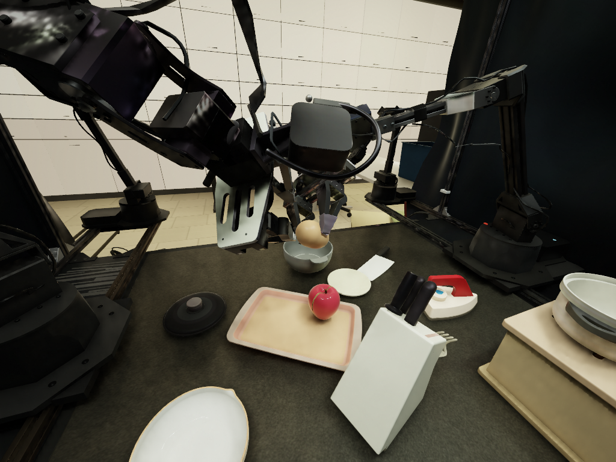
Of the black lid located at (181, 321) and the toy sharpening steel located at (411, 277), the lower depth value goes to the toy sharpening steel.
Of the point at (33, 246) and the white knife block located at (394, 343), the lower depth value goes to the white knife block located at (394, 343).
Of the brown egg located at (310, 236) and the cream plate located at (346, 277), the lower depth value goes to the brown egg.
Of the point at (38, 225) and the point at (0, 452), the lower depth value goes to the point at (0, 452).
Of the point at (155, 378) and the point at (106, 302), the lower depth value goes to the point at (155, 378).
